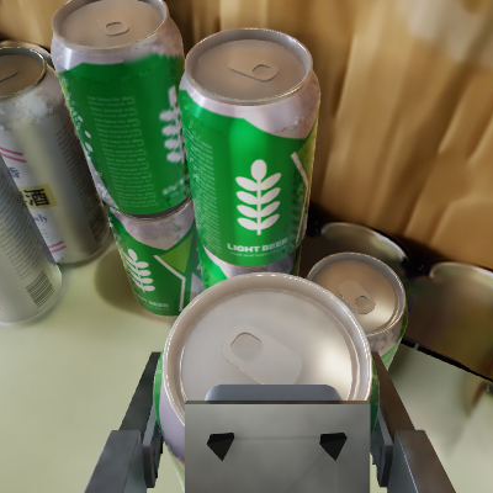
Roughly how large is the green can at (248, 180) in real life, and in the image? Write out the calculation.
Actual span: about 11.6 cm
Opposite edges: (248, 27), (248, 265)
Span in the image = 265 - 27 = 238 px
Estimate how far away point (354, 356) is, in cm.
14.4
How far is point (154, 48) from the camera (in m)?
0.243
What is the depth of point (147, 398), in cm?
15.0
